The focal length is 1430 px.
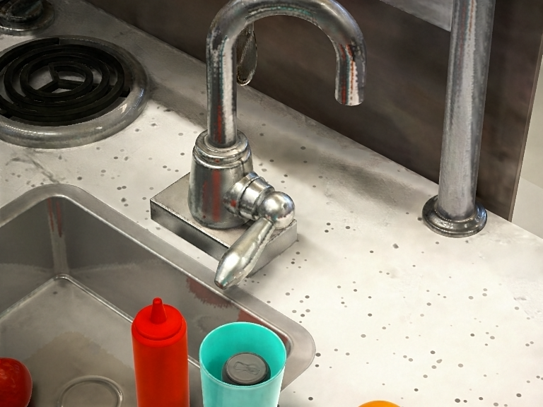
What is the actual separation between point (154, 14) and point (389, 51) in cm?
23.9

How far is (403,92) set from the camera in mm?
982

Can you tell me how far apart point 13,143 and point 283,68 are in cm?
20.5

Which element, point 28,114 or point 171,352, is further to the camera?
point 28,114

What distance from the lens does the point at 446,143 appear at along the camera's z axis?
925 mm

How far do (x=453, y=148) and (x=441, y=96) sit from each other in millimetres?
51

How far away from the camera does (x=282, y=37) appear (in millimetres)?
1039

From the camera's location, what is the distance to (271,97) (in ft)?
3.548

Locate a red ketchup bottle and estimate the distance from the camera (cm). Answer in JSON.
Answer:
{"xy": [162, 334], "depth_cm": 85.7}

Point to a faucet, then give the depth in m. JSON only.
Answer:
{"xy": [348, 83], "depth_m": 0.863}

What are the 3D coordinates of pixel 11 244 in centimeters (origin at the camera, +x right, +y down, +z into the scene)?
(-17.8, 2.8, 97.8)

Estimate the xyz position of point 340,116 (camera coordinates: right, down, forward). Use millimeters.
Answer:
(50, -64, 1039)

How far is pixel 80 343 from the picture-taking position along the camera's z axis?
97.3 cm

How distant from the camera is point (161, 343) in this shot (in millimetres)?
858

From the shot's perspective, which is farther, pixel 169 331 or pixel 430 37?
pixel 430 37

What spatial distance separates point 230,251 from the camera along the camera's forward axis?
2.943 ft

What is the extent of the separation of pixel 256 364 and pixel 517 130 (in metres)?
0.256

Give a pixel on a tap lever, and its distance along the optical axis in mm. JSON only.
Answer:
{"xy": [266, 211], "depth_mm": 906}

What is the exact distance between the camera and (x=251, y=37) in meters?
0.975

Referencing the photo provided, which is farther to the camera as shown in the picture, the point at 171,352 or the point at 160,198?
the point at 160,198
